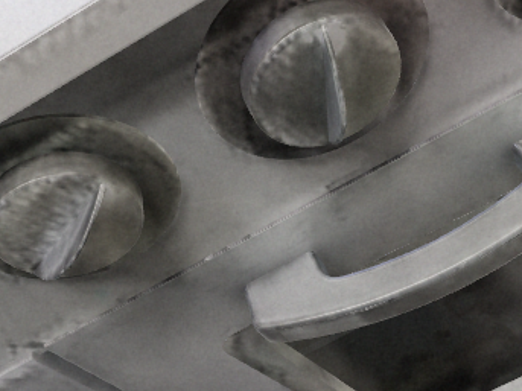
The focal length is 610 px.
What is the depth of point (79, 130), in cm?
14.4
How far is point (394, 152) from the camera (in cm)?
18.1
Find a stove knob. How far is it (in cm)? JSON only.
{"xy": [49, 227], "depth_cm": 15.1}
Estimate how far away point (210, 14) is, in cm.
13.4
